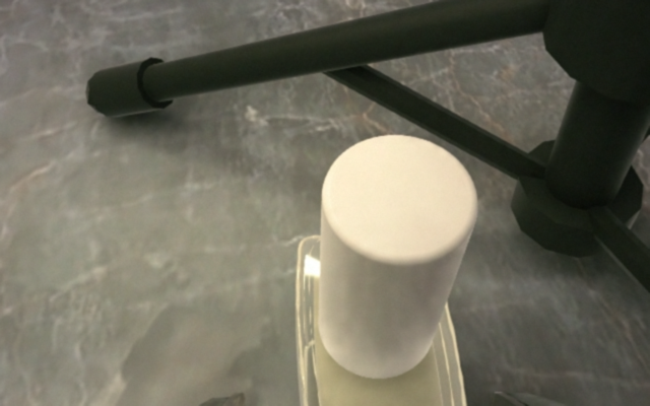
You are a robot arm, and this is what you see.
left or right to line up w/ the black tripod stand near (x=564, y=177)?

right

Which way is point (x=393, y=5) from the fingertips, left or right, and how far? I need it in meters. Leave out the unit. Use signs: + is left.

-0.011

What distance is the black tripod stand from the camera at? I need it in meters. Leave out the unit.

0.124

